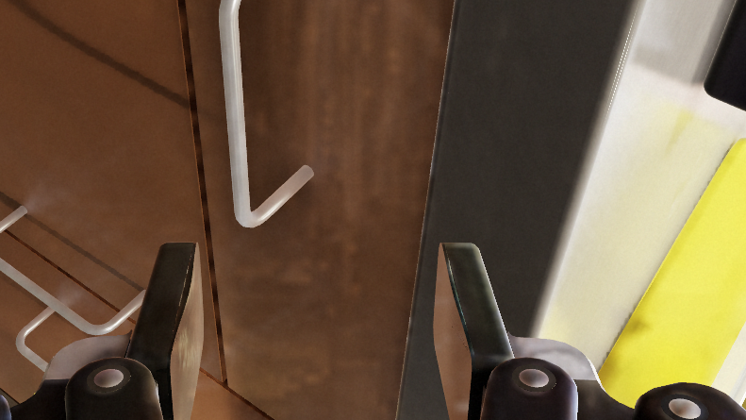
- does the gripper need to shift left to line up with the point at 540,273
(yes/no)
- No.
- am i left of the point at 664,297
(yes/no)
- Yes.
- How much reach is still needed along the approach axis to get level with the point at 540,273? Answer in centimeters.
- 6 centimeters.
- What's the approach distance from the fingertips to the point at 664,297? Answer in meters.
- 0.28 meters.
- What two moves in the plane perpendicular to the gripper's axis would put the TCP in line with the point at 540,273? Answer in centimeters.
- 6 centimeters right, 3 centimeters down.
